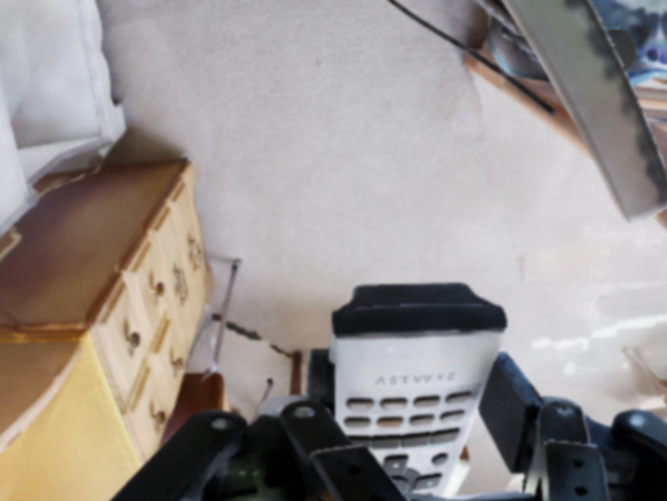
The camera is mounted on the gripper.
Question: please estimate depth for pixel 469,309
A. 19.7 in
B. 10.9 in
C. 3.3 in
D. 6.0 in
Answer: D.

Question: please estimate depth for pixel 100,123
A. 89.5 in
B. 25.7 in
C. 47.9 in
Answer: C.

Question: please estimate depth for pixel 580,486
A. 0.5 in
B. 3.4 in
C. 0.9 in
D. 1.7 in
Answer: B.

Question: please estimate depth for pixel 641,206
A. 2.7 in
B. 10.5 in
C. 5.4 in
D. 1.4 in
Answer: B.

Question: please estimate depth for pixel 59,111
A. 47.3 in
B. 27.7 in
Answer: A.

